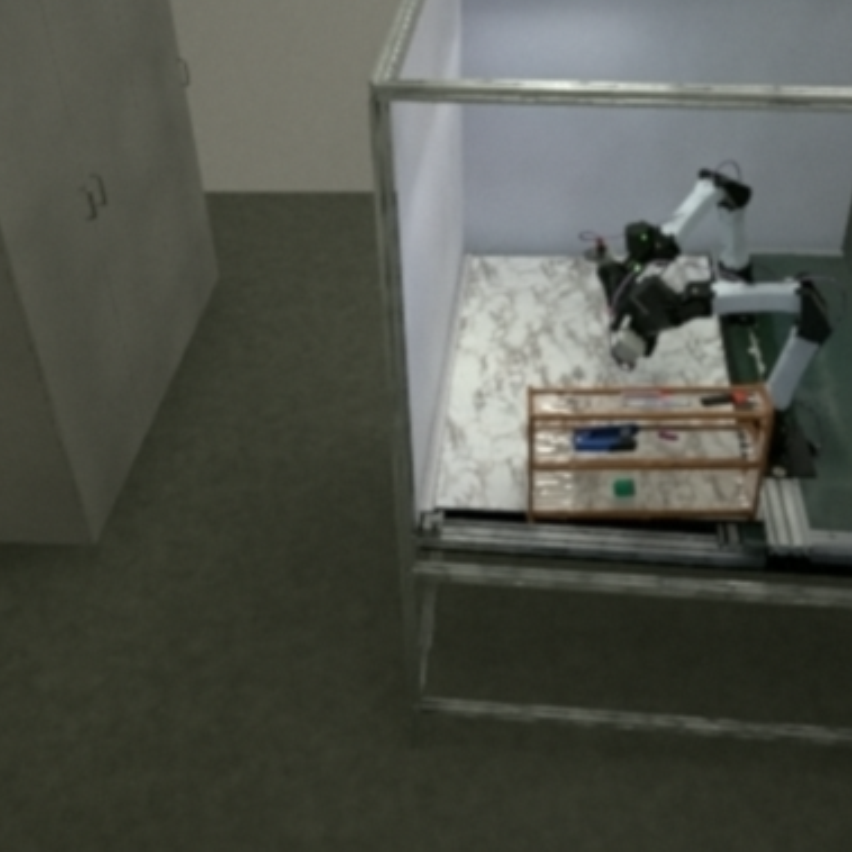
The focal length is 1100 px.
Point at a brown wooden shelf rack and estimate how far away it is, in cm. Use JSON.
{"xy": [724, 457], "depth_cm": 230.3}
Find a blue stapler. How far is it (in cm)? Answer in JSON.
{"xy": [590, 443], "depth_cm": 230.7}
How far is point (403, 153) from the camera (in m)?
1.956
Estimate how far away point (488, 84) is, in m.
1.776
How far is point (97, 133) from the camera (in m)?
3.444
